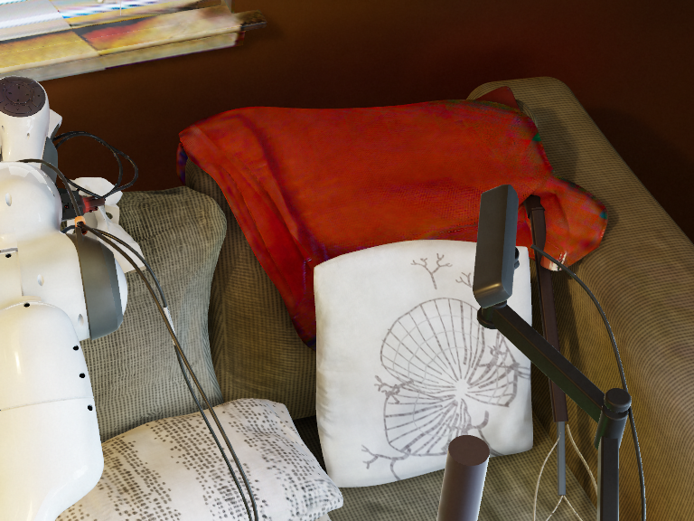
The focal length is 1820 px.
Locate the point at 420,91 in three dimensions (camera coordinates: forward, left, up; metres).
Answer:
(3.282, -0.133, 0.303)

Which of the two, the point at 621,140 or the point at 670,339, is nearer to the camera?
the point at 670,339

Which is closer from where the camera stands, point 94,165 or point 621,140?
point 94,165

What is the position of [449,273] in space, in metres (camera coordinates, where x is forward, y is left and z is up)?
(2.759, -0.155, -0.020)

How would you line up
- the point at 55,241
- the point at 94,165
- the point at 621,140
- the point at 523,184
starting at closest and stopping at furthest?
the point at 55,241
the point at 523,184
the point at 94,165
the point at 621,140

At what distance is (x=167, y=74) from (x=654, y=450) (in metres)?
1.016

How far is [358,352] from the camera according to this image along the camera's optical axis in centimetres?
275.3

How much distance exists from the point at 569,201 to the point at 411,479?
508mm

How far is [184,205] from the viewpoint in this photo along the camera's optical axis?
2.743 metres

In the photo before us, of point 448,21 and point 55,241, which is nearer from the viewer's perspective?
point 55,241

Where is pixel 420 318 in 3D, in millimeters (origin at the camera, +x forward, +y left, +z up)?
(2761, -112, -88)

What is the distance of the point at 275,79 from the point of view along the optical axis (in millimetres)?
3136

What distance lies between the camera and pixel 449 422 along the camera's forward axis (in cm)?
286.2

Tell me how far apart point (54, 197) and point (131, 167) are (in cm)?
112.5

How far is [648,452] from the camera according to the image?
273.8 centimetres

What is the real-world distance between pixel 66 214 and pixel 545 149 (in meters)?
0.911

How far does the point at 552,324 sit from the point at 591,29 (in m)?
0.724

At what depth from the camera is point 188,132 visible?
2.774m

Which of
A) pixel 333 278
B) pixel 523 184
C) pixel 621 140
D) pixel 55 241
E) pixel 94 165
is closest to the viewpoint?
pixel 55 241

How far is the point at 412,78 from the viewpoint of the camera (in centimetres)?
325.3

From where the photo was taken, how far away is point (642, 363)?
8.895 ft

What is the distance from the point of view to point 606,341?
2828 millimetres
